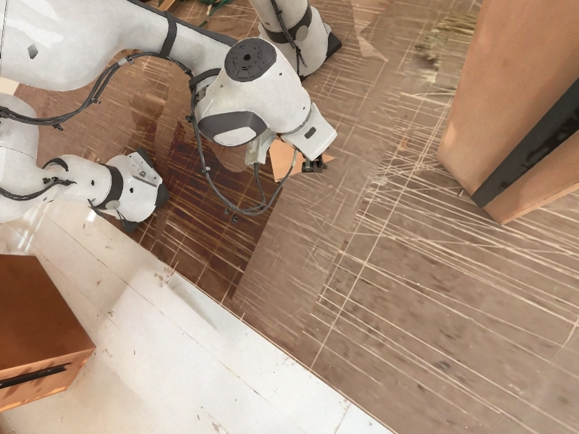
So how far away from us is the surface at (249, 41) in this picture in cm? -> 38.4 cm
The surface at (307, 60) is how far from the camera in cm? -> 72.1 cm
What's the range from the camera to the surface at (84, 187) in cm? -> 66.2 cm
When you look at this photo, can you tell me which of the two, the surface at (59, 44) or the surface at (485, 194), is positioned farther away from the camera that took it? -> the surface at (485, 194)
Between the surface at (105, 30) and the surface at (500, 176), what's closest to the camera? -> the surface at (105, 30)
